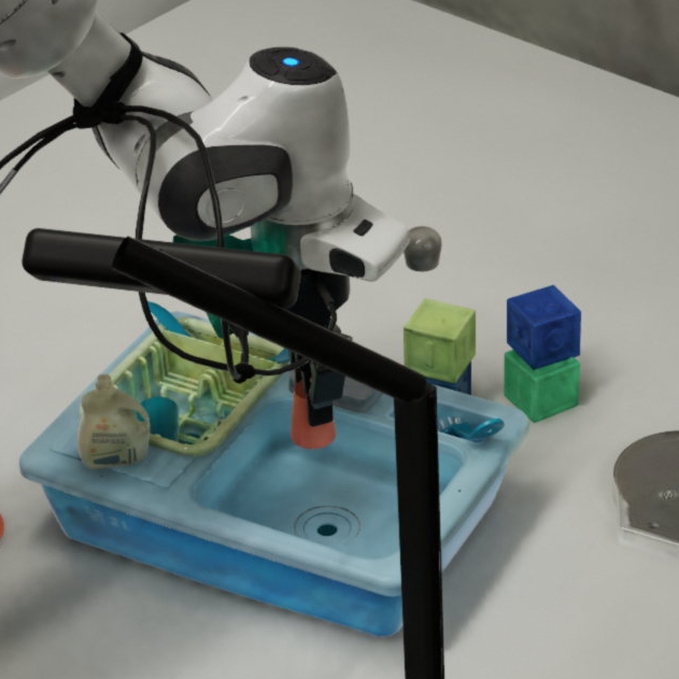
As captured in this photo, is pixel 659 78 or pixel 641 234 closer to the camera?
pixel 641 234

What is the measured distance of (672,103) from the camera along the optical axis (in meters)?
2.713

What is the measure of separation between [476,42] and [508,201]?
375mm

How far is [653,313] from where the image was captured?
2362mm

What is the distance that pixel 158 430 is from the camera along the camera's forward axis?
2097 mm

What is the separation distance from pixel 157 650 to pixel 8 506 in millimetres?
252

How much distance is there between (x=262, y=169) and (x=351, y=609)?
40.8 centimetres

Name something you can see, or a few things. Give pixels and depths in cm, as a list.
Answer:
- red cup (299,402): 200.9 cm
- lime green building block (425,351): 218.1 cm
- blue block (539,341): 219.0 cm
- soap bottle (99,441): 200.2 cm

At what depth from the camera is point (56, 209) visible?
2.563 meters

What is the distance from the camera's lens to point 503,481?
2147mm

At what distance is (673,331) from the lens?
2.335m

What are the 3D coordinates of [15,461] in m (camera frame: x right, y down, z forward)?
(-0.311, 0.117, 2.195)

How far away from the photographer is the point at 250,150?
179.1cm

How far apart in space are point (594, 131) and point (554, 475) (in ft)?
2.100

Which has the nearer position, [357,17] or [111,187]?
[111,187]

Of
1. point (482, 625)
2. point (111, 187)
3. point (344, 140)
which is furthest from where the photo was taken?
point (111, 187)

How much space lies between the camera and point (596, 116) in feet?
8.838

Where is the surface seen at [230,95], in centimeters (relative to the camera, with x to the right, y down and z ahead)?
(-8.6, -19.3, 180.2)
